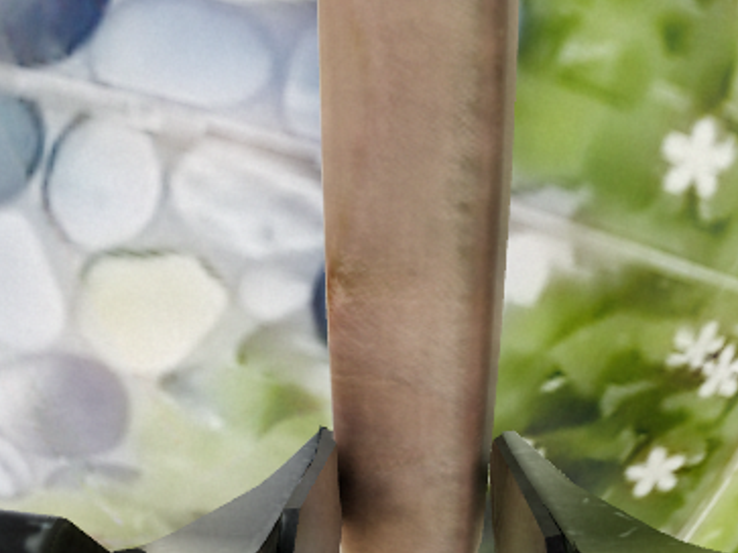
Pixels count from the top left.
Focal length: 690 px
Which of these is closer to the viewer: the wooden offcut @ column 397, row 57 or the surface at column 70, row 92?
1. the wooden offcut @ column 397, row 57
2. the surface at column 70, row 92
1
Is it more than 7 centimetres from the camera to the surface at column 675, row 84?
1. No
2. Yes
2
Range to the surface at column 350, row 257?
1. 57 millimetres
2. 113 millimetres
2
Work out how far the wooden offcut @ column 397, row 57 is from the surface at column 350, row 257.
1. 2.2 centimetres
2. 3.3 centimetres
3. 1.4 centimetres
2
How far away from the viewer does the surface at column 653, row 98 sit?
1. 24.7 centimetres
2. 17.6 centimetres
2
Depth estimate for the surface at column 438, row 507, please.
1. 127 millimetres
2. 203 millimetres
1
